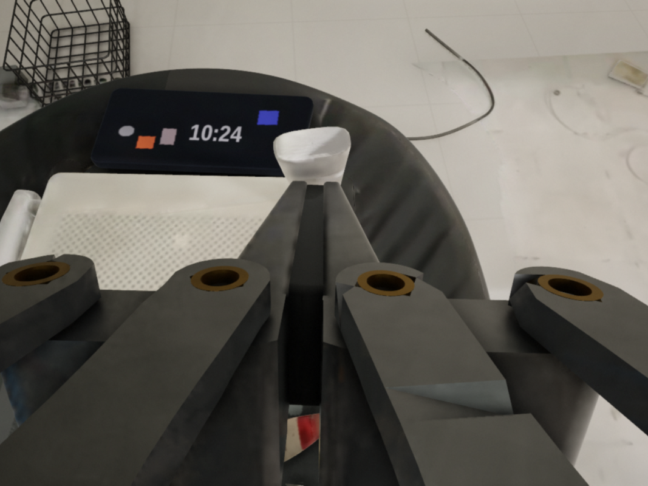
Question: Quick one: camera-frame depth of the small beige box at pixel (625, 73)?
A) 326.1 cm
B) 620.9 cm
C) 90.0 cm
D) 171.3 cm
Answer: C

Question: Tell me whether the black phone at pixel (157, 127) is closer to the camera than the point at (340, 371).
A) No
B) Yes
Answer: A

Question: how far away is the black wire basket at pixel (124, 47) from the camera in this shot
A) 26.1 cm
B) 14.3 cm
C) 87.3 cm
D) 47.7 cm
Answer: C

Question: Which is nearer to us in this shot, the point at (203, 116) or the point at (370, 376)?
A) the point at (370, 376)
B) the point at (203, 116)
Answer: A

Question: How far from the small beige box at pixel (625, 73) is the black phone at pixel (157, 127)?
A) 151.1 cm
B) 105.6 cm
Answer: B

